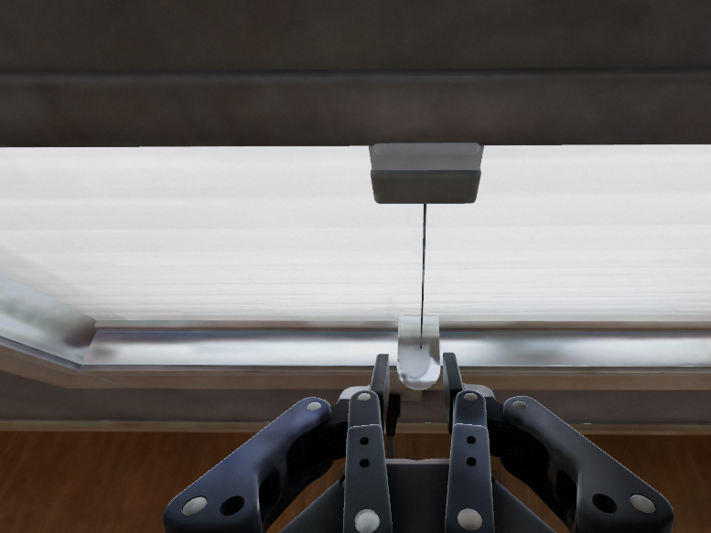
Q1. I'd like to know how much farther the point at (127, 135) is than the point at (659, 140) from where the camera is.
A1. 3.4 cm

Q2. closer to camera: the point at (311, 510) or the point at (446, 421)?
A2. the point at (311, 510)

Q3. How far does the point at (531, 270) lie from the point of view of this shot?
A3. 25.0 cm

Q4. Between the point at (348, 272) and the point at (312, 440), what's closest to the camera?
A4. the point at (312, 440)

